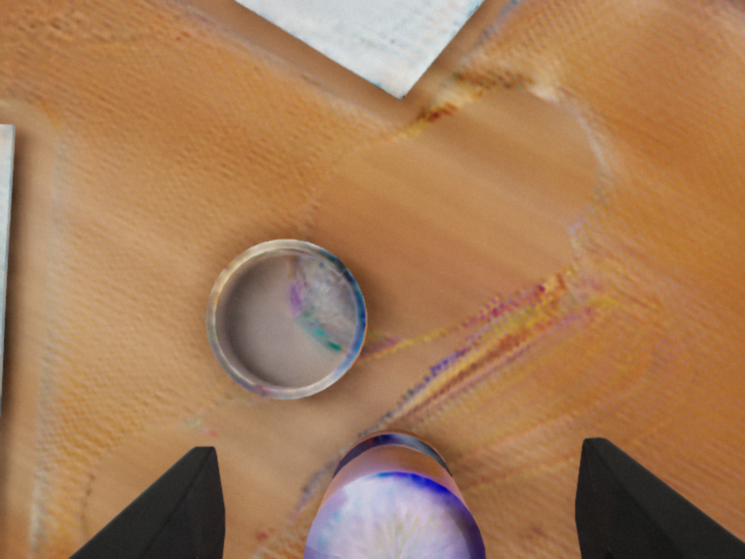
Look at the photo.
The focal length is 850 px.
What's the spacing between the jaw tips and the small round cap @ (271,309)? A rough figure will do.
Answer: 5 cm
What's the spacing between the jaw tips and pixel (272,16)? A rough figure will do.
Answer: 9 cm
What's the spacing between the jaw tips and pixel (238,299)? A rough figure will do.
Answer: 5 cm
What's the spacing between the jaw tips and pixel (268,19)? A rough figure will do.
Answer: 9 cm
